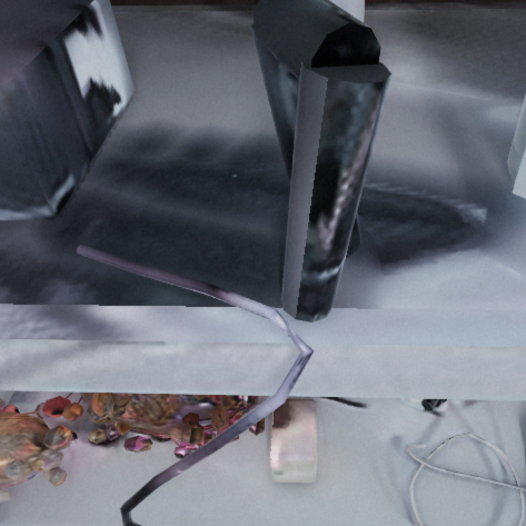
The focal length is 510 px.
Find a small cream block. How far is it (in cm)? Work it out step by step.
Pixel: (298, 462)
Opposite edges: (293, 398), (293, 482)
Size in the image = 482 − 398 = 84 px
Real size ≈ 10.2 cm
Distance from the camera = focal length × real size / size in the image = 510 × 10.2 / 84 = 61.9 cm
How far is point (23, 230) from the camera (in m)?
0.369
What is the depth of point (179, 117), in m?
0.487
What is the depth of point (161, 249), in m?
0.351
